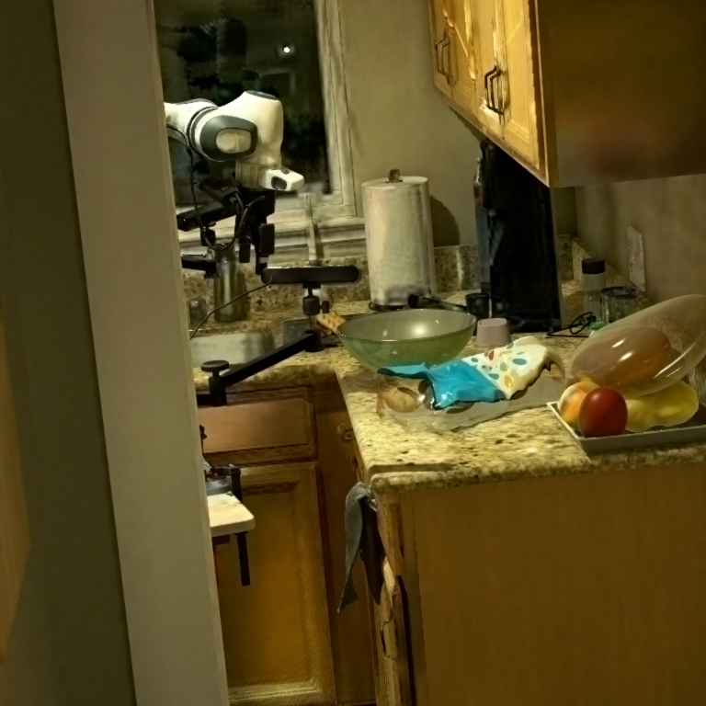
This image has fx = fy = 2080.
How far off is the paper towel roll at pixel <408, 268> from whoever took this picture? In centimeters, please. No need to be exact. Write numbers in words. four hundred ninety-one centimetres
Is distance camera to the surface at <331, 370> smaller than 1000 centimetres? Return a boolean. true
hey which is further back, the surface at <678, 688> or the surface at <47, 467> the surface at <678, 688>
